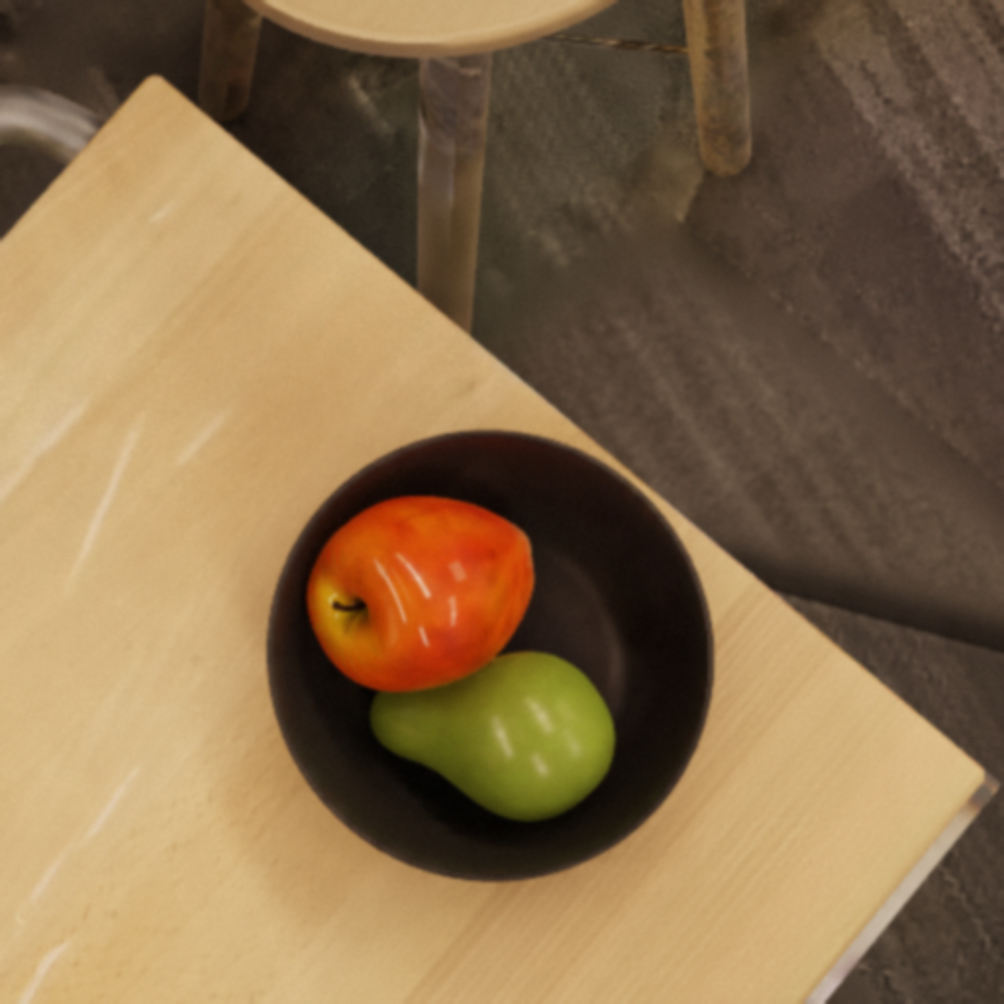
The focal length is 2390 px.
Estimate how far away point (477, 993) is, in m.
0.952
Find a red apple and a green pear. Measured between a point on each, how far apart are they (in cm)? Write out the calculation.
Red apple: pixel (391, 583), depth ≈ 88.5 cm
Green pear: pixel (504, 718), depth ≈ 90.0 cm
Gap in the image plane ≈ 6.7 cm
Depth gap = 90.0 - 88.5 = 1.5 cm
Total distance = √(gap in the image plane² + depth gap²) = √(6.7² + 1.5²) = 6.9 cm
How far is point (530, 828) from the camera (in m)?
0.938
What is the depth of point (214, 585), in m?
0.972
